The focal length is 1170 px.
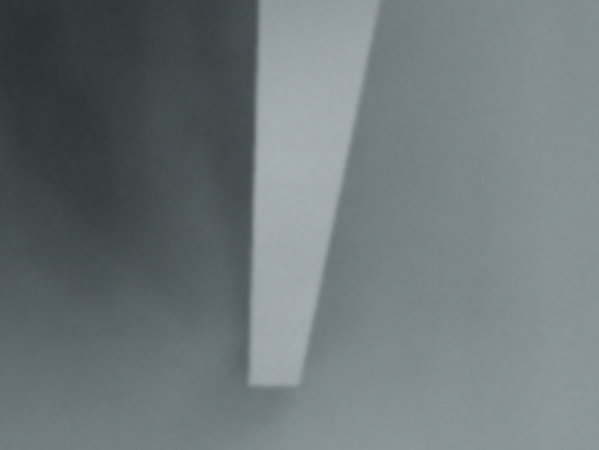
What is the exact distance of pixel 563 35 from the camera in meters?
1.068

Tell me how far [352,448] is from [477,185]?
10.10 inches

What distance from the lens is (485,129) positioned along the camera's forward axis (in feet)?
3.380

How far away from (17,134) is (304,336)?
352mm

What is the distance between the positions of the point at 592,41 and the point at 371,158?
0.243 m

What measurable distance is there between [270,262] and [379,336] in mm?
328

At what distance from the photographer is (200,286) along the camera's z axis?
96.7cm

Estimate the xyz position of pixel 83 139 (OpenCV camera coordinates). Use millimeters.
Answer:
(-181, -71, 1008)

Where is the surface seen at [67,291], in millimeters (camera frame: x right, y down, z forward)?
(-186, 54, 961)

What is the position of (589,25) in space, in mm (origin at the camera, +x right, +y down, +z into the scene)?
(270, -186, 1073)

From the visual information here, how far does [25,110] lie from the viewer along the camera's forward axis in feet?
3.329

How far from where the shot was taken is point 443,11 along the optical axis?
3.510 ft

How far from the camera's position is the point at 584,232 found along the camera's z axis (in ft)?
3.281

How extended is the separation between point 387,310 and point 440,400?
0.087 m

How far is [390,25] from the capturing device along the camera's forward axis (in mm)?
1062

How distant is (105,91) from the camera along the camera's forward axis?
102.4 cm

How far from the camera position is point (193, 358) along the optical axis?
94.6 centimetres

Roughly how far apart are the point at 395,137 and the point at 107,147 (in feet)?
0.806
